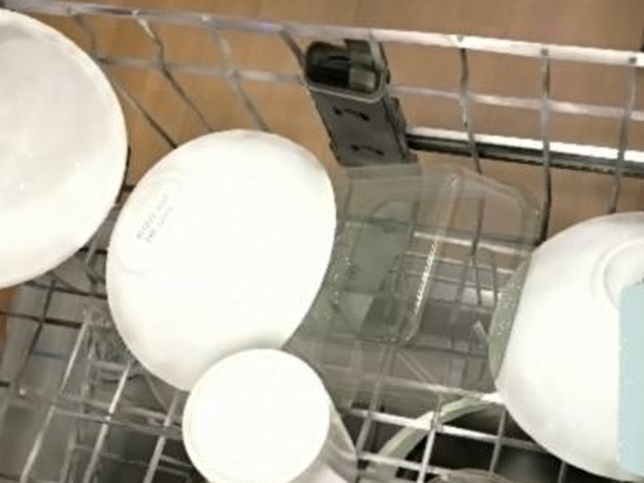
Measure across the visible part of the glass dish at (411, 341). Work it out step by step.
Actual size ≈ 14.3 cm
Opposite edges: (382, 405), (442, 162)
Size in pixels = √((442 - 382)² + (405 - 162)²) = 250 px
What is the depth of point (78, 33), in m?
1.445
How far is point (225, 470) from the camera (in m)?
0.568
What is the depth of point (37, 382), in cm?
114.1
